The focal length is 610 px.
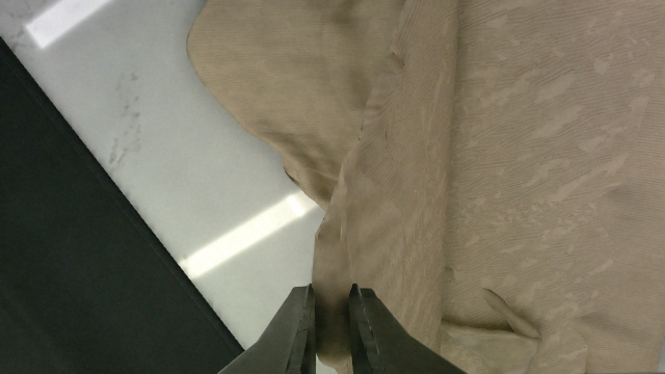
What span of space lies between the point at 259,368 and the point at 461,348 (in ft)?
0.593

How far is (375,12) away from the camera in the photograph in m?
0.217

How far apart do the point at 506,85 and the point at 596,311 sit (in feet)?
0.341

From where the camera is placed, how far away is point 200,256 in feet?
0.839

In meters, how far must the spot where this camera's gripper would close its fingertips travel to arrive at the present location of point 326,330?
0.011

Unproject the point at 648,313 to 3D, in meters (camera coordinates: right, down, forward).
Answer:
(0.130, 0.052, 0.251)

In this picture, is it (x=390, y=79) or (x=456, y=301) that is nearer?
(x=390, y=79)

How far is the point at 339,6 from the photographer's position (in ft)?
0.709

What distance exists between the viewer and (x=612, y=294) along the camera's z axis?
0.250m

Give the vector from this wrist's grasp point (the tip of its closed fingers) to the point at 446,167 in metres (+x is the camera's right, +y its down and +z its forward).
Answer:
(0.042, -0.029, 0.080)

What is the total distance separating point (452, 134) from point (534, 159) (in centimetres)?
3.3

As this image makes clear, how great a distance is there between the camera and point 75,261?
0.252m

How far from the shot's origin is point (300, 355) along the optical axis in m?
0.101

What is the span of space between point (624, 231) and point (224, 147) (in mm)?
160

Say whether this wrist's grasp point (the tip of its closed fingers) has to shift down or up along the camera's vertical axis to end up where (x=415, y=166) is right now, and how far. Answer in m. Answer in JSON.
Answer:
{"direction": "up", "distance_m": 0.029}

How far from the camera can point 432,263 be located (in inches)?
8.85

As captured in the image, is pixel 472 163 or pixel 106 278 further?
pixel 106 278

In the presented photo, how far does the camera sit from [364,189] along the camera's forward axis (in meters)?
0.162

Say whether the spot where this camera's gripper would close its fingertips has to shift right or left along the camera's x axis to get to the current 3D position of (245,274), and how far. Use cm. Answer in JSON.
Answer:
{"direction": "left", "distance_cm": 3.6}

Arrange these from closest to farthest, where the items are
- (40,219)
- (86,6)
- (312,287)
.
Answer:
1. (312,287)
2. (86,6)
3. (40,219)

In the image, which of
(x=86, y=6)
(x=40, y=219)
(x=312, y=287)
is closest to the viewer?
(x=312, y=287)

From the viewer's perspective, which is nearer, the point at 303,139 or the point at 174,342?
the point at 303,139

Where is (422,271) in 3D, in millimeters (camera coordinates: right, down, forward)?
(31, 29, 213)

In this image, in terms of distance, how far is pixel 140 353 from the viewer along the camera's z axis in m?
0.265

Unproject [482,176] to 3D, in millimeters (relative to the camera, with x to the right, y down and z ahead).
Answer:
(57, -4, 232)

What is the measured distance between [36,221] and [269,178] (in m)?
0.095

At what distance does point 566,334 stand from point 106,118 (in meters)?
0.206
